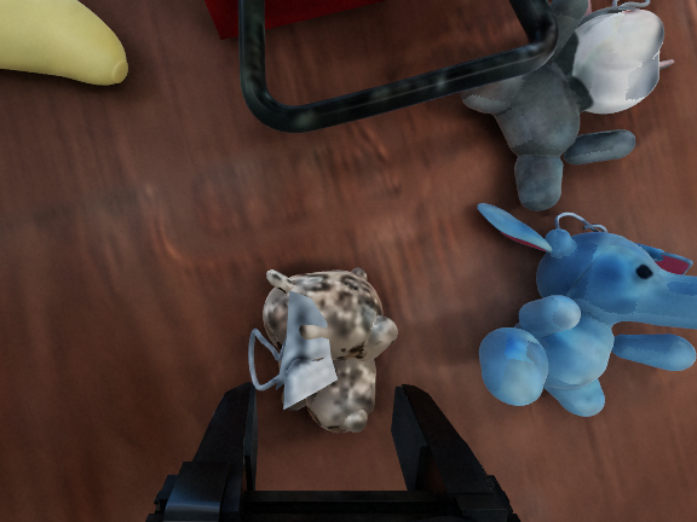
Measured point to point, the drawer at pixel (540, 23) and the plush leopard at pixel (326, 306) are 11 cm apart.
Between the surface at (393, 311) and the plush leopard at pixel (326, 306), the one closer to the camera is the plush leopard at pixel (326, 306).
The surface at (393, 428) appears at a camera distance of 14 cm.
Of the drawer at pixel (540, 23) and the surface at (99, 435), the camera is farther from the surface at (99, 435).
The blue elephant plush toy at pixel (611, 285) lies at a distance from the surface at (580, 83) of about 7 cm.
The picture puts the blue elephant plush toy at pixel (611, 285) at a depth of 13 cm.
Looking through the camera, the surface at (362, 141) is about 15 cm away.
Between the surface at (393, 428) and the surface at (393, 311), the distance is 5 cm.
